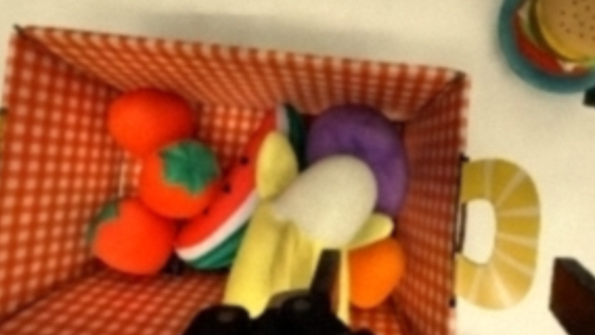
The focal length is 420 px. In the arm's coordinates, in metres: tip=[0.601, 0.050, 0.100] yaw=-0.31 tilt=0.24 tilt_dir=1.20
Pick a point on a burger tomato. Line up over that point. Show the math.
Burger tomato: at (539, 59)
Going straight down, the gripper lands at: (403, 221)
Offset right in the image ≈ 0.098 m
Offset up in the image ≈ 0.124 m
Image right, in the arm's axes = (cos(yaw), sin(yaw)) = (cos(-0.31), sin(-0.31)) = (0.952, -0.305)
Image up, in the arm's axes = (-sin(yaw), cos(yaw)) = (0.305, 0.952)
Move = offset right × image right + offset up × image up = 0.098 × (0.952, -0.305) + 0.124 × (0.305, 0.952) = (0.131, 0.088) m
Target = tip + move = (0.601, 0.050) + (0.131, 0.088) = (0.732, 0.138) m
Length of the move = √(0.131² + 0.088²) = 0.158 m
Lined up to begin with (within 0.02 m)? 0.158 ≥ 0.02, so no
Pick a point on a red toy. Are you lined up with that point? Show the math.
Red toy: at (143, 118)
Going straight down, the gripper lands at: (403, 221)
Offset right in the image ≈ -0.176 m
Offset up in the image ≈ 0.067 m
Image right, in the arm's axes = (cos(yaw), sin(yaw)) = (cos(-0.31), sin(-0.31)) = (0.952, -0.305)
Image up, in the arm's axes = (-sin(yaw), cos(yaw)) = (0.305, 0.952)
Move = offset right × image right + offset up × image up = -0.176 × (0.952, -0.305) + 0.067 × (0.305, 0.952) = (-0.147, 0.117) m
Target = tip + move = (0.601, 0.050) + (-0.147, 0.117) = (0.454, 0.167) m
Length of the move = √((-0.147)² + 0.117²) = 0.188 m
Lined up (within 0.02 m)? 0.188 ≥ 0.02, so no
